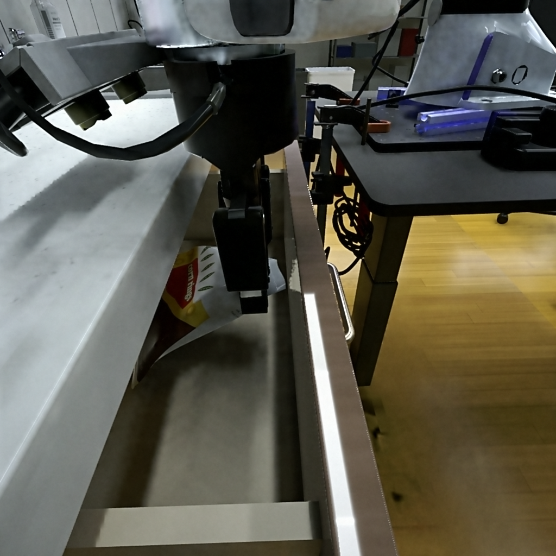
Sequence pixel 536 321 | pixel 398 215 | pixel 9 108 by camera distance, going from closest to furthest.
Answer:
1. pixel 9 108
2. pixel 398 215
3. pixel 536 321

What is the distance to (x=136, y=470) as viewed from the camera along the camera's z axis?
0.227 meters

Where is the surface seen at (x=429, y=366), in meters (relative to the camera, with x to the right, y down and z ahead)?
(0.515, 0.302, 1.119)

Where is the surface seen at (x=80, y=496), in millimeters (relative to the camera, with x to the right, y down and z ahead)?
(-60, 66, 100)

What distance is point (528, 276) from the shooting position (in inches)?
58.80

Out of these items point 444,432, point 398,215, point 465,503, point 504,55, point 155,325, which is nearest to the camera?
point 155,325

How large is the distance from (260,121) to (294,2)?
6.6 cm

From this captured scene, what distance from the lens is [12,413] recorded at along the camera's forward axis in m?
0.085

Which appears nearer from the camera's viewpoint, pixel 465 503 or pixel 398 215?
pixel 398 215

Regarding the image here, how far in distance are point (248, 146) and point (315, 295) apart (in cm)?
9.1

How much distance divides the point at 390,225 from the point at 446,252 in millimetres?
1171

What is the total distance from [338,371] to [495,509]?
96.9 centimetres

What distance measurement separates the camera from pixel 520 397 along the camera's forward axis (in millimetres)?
1025

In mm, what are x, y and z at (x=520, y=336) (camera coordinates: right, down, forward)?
(899, 218, 1216)

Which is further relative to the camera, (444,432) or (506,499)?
(444,432)

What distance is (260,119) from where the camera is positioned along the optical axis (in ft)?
0.589

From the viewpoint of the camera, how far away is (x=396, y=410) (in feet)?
3.268

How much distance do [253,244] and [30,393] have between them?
0.397 ft

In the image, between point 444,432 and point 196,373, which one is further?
point 444,432

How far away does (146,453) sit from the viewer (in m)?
0.236

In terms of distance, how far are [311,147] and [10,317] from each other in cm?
64.0

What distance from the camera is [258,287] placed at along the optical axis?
211mm

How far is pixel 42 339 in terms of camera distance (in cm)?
10.5
